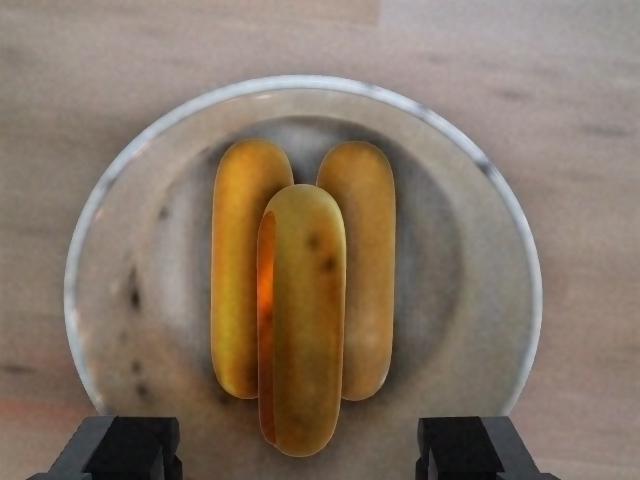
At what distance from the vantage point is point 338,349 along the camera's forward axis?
156 millimetres

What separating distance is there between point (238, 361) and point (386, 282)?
0.046 metres

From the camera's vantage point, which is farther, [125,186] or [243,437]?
[243,437]

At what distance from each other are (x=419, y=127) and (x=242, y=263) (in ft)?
0.189

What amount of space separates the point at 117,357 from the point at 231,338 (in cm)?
3.0

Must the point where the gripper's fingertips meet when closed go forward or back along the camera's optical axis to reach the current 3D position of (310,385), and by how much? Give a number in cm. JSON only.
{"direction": "forward", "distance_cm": 4.7}

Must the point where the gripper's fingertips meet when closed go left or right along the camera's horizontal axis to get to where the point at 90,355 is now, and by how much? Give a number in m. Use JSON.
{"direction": "left", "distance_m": 0.052}

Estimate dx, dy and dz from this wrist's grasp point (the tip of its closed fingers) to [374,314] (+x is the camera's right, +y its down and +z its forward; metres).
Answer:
(0.018, -0.016, 0.059)

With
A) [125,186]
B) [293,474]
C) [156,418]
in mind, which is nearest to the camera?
[156,418]

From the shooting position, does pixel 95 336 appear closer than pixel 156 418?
No

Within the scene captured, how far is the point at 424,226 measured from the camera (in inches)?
6.98

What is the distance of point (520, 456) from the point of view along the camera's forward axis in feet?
0.291

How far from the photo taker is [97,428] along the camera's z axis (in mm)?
96

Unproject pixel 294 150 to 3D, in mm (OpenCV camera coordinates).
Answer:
(-7, -25, 173)

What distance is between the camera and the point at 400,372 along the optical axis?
0.186 m

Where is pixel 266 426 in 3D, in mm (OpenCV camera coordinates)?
(-14, 49, 160)

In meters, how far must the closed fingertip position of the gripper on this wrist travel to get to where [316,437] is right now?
0.056

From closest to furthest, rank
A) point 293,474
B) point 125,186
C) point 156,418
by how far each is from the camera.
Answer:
point 156,418 < point 125,186 < point 293,474

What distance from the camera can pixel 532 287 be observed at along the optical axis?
139mm

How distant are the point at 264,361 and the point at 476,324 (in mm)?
58

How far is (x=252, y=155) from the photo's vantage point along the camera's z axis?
0.155 metres

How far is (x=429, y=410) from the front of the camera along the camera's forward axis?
0.555 feet

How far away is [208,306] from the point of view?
0.613ft

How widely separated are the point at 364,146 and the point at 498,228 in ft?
0.131

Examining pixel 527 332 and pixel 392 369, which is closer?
pixel 527 332

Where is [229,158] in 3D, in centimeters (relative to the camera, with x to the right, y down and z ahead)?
(-2.3, -2.1, 15.7)
